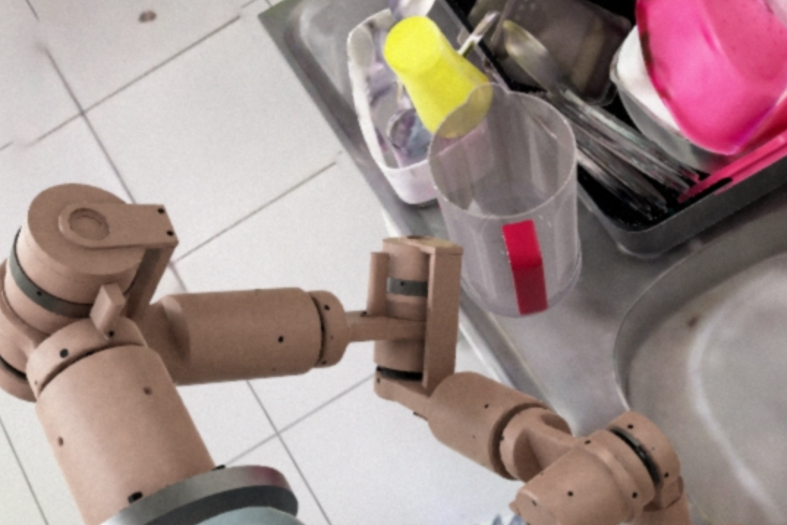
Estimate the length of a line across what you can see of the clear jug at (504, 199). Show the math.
Actual size ≈ 12.9 cm
Endpoints: (438, 202), (575, 197)
Size in the image = √((575 - 438)² + (202 - 197)²) = 137 px
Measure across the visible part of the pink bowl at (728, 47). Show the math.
Actual size ≈ 12.7 cm
Endpoints: (654, 87), (780, 21)
Size in the image = √((780 - 654)² + (87 - 21)²) = 142 px
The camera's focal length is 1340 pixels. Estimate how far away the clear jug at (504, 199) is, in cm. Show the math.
Depth = focal length × actual size / size in the image = 1340 × 12.9 / 137 = 126.2 cm
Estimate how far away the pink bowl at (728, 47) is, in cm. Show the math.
Depth = focal length × actual size / size in the image = 1340 × 12.7 / 142 = 119.8 cm
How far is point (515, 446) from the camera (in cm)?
99.1
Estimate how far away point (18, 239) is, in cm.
91.6
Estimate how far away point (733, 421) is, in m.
1.384
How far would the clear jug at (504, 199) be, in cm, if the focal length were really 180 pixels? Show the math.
Depth = focal length × actual size / size in the image = 180 × 12.9 / 137 = 16.9 cm
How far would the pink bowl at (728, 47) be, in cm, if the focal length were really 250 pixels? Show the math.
Depth = focal length × actual size / size in the image = 250 × 12.7 / 142 = 22.4 cm
